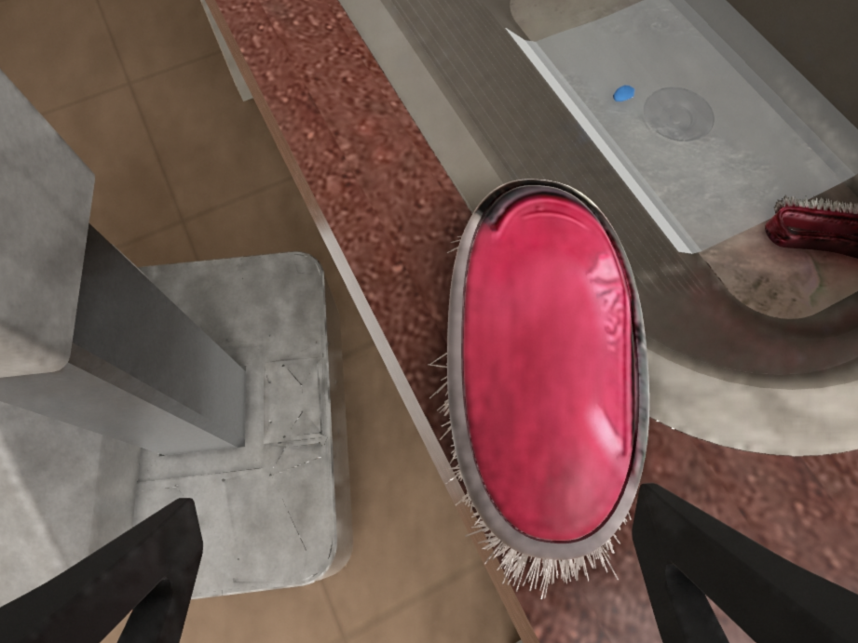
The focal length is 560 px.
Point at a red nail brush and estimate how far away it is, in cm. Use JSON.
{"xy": [833, 234], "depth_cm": 47.2}
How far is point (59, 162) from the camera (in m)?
0.387
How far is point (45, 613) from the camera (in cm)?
7.1
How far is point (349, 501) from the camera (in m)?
0.929
